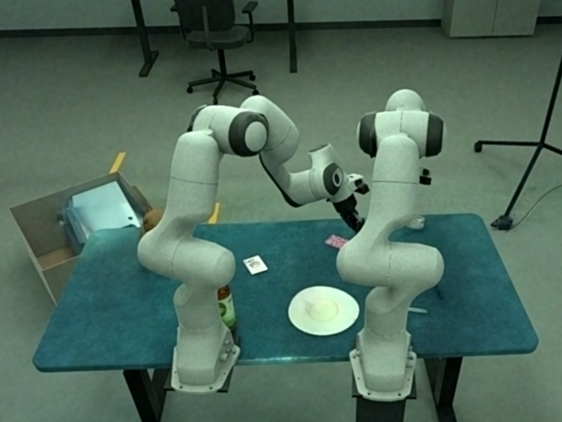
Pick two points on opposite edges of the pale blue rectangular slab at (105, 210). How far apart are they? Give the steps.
Physical span ≈ 31.1 cm
Opposite edges: (70, 223), (128, 203)
Span in pixels = √((128 − 70)² + (223 − 203)²) = 61 px
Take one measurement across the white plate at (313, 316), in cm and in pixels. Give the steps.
Physical span ≈ 21.3 cm
Opposite edges: (288, 310), (358, 310)
Span in pixels = 358 − 288 = 70 px
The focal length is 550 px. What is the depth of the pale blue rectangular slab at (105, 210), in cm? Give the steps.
Depth = focal length × physical span / span in pixels = 550 × 31.1 / 61 = 280.4 cm
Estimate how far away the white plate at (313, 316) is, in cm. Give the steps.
Depth = focal length × physical span / span in pixels = 550 × 21.3 / 70 = 167.4 cm
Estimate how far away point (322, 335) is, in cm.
162.9
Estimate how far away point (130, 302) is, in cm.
174.6
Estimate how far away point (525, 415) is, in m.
2.279
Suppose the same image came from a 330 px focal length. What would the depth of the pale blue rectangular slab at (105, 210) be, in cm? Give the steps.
Depth = focal length × physical span / span in pixels = 330 × 31.1 / 61 = 168.2 cm
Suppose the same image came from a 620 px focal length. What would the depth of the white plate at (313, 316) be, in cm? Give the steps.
Depth = focal length × physical span / span in pixels = 620 × 21.3 / 70 = 188.7 cm
